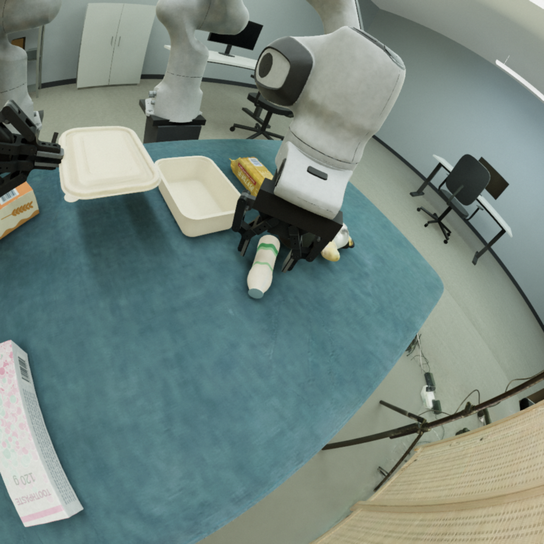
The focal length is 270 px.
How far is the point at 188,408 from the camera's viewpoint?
0.871 ft

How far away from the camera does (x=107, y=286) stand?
314 mm

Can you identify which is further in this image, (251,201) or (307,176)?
(251,201)

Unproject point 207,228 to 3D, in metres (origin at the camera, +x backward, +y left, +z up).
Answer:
(-0.424, 0.106, 0.072)

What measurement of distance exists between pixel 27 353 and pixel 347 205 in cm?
76.2

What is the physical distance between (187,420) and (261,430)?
0.088m

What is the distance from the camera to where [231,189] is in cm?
46.3

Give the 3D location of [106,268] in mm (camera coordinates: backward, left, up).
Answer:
(-329, 236, 5)

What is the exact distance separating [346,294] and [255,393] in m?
0.258

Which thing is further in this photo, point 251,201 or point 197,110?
point 197,110

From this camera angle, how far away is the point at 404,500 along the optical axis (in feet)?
2.157

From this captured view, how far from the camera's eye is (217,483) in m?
0.221

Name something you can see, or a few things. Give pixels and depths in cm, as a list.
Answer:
- beige food container [181,181]: 50.1 cm
- beige rectangular container lid [84,163]: 25.0 cm
- white socket strip [425,394]: 131.5 cm

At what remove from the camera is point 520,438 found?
50.7cm

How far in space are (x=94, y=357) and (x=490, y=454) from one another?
3.949 feet

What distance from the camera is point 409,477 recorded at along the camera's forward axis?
0.816 meters

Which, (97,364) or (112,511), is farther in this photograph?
(97,364)

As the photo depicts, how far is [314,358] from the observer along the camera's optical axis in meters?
0.370
